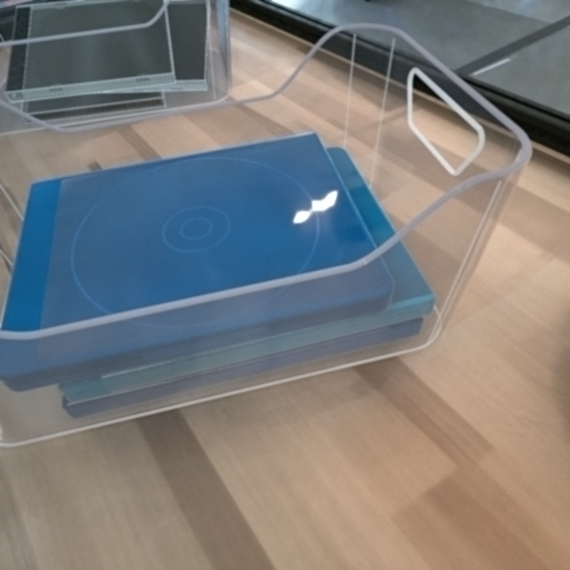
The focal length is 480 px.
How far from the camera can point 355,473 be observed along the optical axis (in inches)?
7.86

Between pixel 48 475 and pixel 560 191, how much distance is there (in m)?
0.343

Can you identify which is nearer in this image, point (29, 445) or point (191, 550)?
point (191, 550)

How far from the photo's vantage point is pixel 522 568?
0.172m

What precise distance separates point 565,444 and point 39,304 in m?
0.236

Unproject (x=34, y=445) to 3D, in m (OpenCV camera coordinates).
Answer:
(-0.114, 0.073, 0.218)

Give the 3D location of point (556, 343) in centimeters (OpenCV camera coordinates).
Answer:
(13.5, 2.9, 23.8)

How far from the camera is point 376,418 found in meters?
0.216

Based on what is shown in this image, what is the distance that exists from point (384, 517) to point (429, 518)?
17 millimetres

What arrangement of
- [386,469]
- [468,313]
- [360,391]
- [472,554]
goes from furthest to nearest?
[468,313]
[360,391]
[386,469]
[472,554]

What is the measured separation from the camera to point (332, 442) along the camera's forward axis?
21.0cm

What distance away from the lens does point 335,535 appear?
18.4cm

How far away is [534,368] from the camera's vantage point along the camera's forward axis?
22.9 cm

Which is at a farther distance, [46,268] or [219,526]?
[46,268]

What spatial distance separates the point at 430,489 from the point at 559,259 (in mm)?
164

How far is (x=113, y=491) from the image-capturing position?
20.1 cm

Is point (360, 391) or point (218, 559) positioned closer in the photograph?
point (218, 559)

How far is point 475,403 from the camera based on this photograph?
0.218m

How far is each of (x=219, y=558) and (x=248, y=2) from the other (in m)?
0.619

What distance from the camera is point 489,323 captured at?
0.817 feet

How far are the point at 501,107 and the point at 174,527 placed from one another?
0.368m

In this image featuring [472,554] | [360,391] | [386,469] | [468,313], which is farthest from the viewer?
[468,313]

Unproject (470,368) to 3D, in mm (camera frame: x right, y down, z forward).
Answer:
(90, 40, 231)
